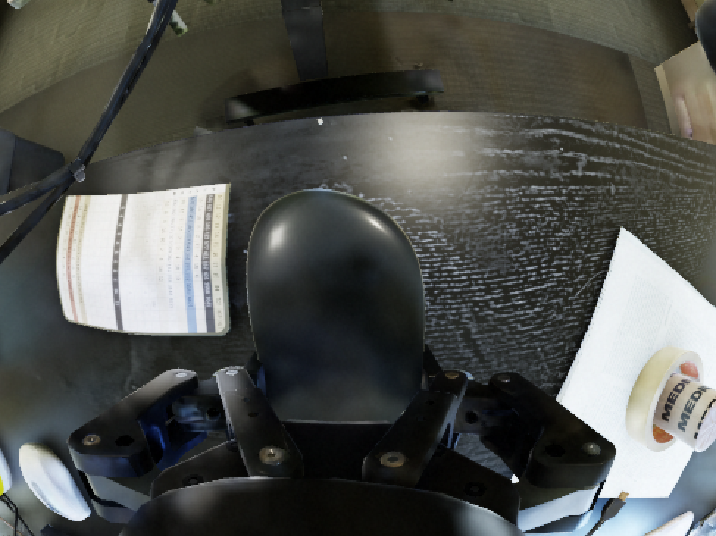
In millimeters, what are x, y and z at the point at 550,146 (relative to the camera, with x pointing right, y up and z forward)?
(139, 87, 209)

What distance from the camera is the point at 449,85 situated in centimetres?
91.9

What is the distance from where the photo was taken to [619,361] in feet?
0.703

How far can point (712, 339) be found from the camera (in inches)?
8.55

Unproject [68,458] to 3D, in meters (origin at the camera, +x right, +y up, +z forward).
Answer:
(-0.277, -0.186, 0.208)

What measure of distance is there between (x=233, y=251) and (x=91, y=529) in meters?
0.364

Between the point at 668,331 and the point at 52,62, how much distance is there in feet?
6.406

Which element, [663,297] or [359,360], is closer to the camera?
[359,360]

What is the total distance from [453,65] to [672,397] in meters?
1.044

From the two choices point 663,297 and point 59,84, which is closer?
point 663,297

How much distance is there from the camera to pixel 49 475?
0.600ft

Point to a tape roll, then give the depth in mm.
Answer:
(634,416), 205 mm

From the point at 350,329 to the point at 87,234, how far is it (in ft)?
0.679

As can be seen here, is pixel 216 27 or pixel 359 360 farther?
pixel 216 27

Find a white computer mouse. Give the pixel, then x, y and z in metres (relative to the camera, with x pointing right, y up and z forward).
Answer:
(40, 470), at (-0.295, -0.192, 0.179)

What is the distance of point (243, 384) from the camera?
104 mm

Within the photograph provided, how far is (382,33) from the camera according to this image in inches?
35.58

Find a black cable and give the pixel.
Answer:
(607,508)

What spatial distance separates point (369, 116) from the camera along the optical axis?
204 mm

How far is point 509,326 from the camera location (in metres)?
0.214
